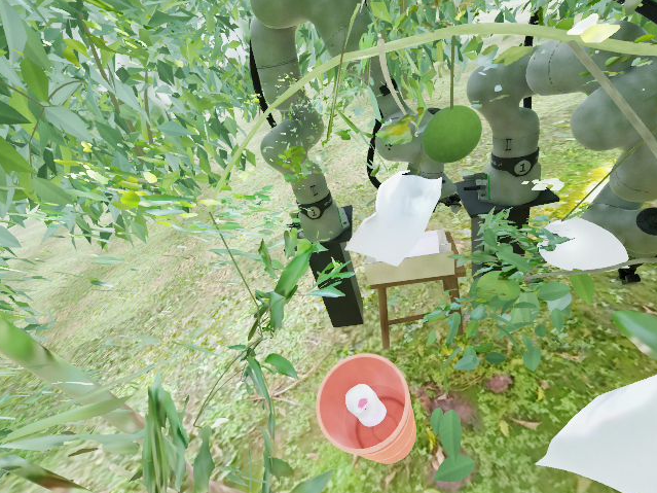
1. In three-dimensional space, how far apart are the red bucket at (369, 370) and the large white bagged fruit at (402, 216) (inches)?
29.4 inches
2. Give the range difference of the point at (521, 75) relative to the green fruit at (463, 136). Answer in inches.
15.8 inches
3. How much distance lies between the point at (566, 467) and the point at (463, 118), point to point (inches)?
16.4 inches
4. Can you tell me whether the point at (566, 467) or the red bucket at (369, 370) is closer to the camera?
the point at (566, 467)
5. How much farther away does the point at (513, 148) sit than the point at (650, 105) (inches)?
14.5 inches
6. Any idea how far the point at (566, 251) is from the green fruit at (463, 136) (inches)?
11.1 inches
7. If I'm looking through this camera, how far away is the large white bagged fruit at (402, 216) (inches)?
16.7 inches
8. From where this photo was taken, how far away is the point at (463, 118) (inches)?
15.0 inches
